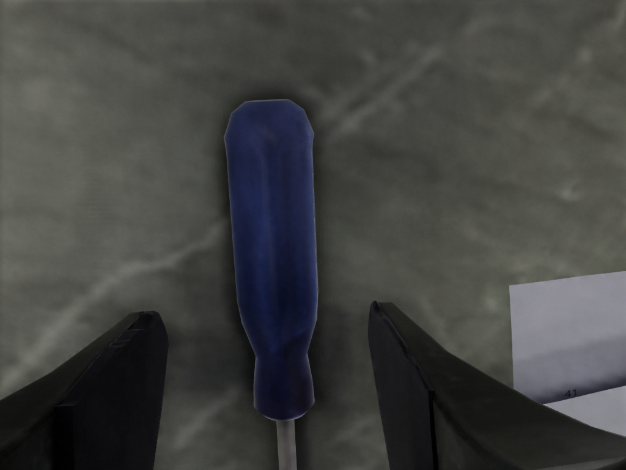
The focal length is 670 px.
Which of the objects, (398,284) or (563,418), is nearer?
(563,418)

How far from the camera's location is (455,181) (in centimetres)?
16.8

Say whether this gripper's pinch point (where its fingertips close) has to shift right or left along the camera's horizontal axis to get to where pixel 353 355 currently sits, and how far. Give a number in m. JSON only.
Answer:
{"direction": "right", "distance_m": 0.023}

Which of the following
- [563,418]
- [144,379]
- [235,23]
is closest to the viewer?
[563,418]

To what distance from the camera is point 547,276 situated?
175mm

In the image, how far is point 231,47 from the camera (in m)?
0.158

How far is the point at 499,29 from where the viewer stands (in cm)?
16.0

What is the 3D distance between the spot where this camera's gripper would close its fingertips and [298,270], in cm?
1.6

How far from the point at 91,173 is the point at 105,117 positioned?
1.4 cm

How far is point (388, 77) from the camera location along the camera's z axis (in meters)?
0.161

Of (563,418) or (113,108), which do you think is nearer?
(563,418)

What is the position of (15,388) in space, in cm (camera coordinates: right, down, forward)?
(-7.9, 4.1, 17.8)

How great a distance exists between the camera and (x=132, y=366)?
0.124m

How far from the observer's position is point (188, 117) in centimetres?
16.2

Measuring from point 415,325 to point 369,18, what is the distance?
76mm

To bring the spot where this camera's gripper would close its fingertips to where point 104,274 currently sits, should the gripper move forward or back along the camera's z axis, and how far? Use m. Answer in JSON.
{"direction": "forward", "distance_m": 0.029}

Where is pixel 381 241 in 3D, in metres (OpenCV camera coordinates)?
(0.018, 0.002, 0.171)

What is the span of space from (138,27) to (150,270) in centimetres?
5.9

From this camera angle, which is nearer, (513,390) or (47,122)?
(513,390)

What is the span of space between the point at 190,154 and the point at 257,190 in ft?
0.086

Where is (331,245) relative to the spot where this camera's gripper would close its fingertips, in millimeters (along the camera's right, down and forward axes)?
(17, -12, 29)

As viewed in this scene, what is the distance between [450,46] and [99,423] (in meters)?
0.114

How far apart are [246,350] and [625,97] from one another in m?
0.115

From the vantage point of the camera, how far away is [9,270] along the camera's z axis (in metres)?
0.170

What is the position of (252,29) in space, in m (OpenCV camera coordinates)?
(-0.014, -0.048, 0.158)

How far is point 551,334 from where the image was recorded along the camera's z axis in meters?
0.179

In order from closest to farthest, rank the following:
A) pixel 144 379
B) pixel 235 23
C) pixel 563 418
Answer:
pixel 563 418 < pixel 144 379 < pixel 235 23
